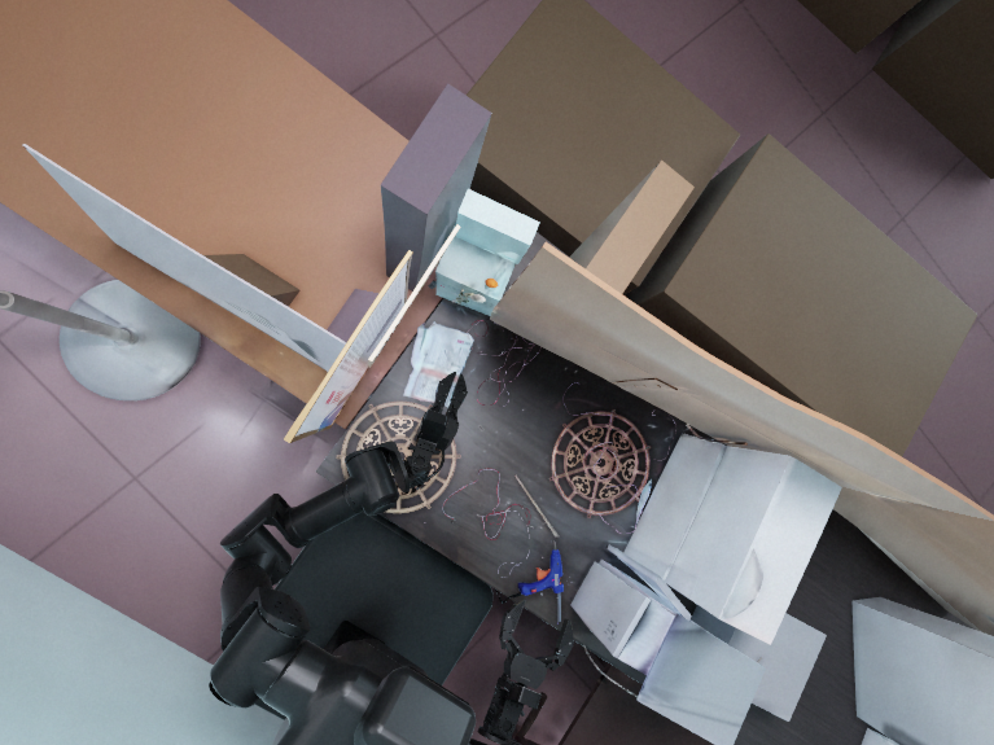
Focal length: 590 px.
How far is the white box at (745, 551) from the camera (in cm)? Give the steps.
Actual span ≈ 33.7 cm
Endpoints: (716, 616), (790, 456)
Span in pixels = √((790 - 716)² + (616 - 456)²) = 176 px
Distance from the camera = focal length · actual span / span in pixels = 590 · 33.7 / 176 = 113.0 cm
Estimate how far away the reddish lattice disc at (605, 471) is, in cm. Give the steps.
Actual span ≈ 26.4 cm
Endpoints: (571, 421), (629, 505)
Span in pixels = √((629 - 571)² + (505 - 421)²) = 102 px
Distance from the camera = focal length · actual span / span in pixels = 590 · 26.4 / 102 = 152.7 cm
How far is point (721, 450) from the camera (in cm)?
136.4
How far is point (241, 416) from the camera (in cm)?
201.5
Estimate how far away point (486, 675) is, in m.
2.151
